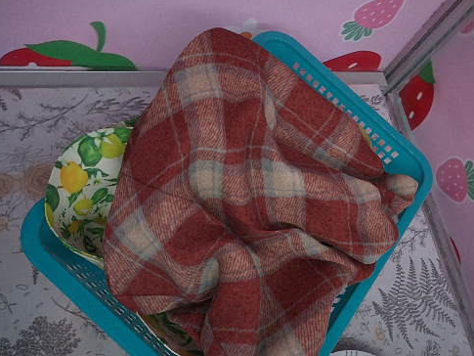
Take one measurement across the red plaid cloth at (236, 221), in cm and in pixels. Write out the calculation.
Physical size ≈ 25.1 cm
Opposite edges: (168, 319), (324, 96)
Size in pixels = √((324 − 168)² + (319 − 96)²) = 272 px
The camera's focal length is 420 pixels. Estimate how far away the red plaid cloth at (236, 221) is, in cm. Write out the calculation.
Depth = focal length × physical size ÷ size in pixels = 420 × 25.1 ÷ 272 = 38.8 cm
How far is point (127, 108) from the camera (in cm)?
50.6
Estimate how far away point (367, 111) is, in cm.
49.1
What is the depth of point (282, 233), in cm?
37.4
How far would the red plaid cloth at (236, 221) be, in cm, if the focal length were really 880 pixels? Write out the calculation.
Depth = focal length × physical size ÷ size in pixels = 880 × 25.1 ÷ 272 = 81.2 cm
